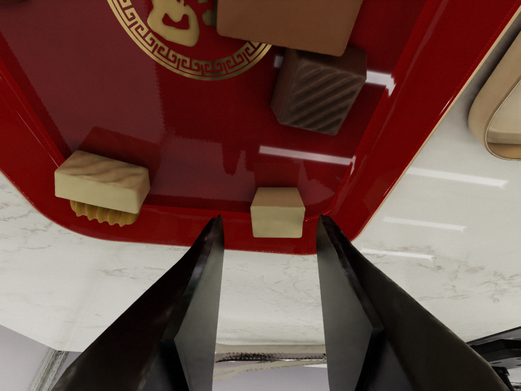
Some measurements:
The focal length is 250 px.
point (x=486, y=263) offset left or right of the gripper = Right 6.8 in
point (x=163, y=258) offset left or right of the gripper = Left 3.4 in
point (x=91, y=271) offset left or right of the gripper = Left 6.3 in
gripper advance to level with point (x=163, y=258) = 2.3 in
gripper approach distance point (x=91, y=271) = 2.8 in
